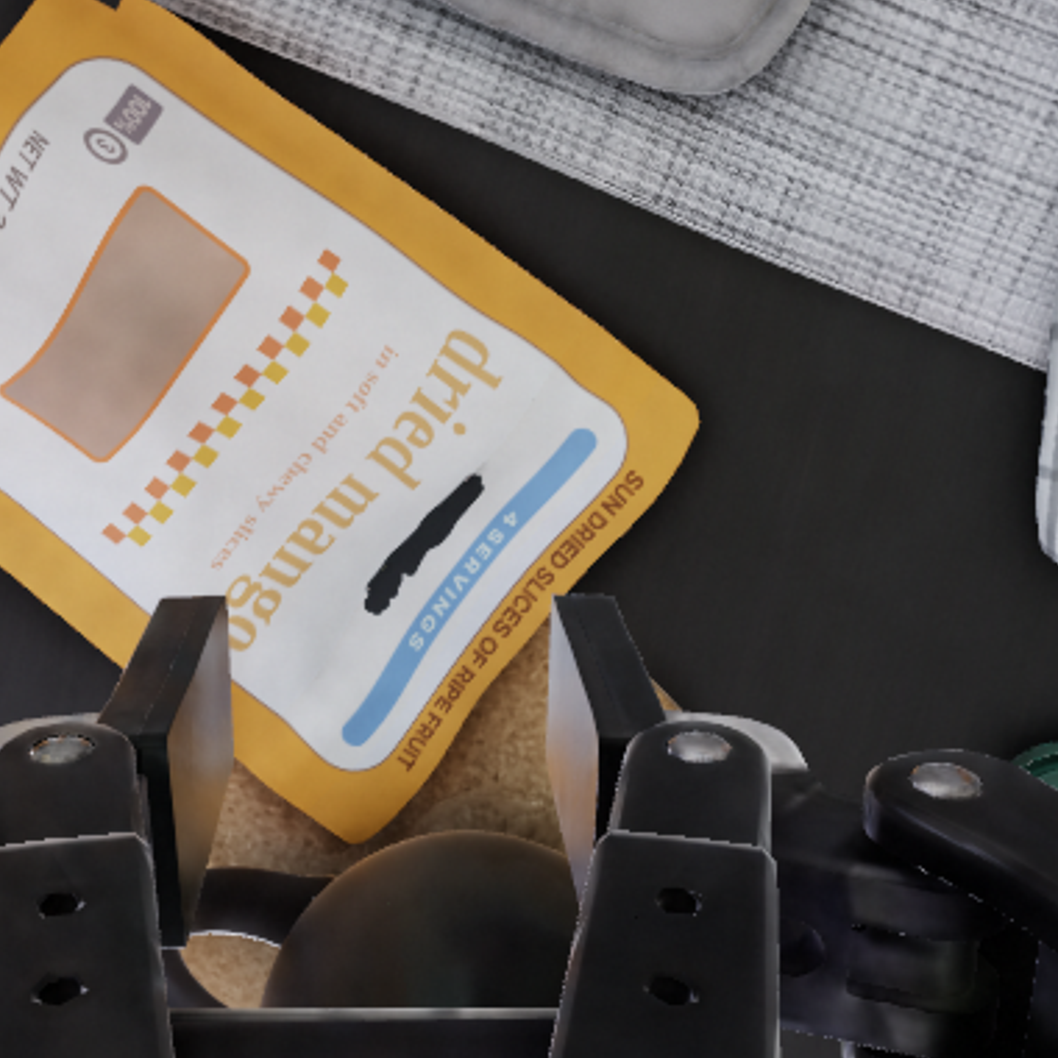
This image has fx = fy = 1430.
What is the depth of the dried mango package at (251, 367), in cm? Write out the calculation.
Real span ≈ 13.7 cm
Edges: (61, 617), (396, 178)
Span in pixels = √((396 - 61)² + (617 - 178)²) = 552 px
Distance = focal length · real span / span in pixels = 1430 · 13.7 / 552 = 35.5 cm
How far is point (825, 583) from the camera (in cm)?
38.2
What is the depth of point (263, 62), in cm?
35.2
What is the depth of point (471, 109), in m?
0.354
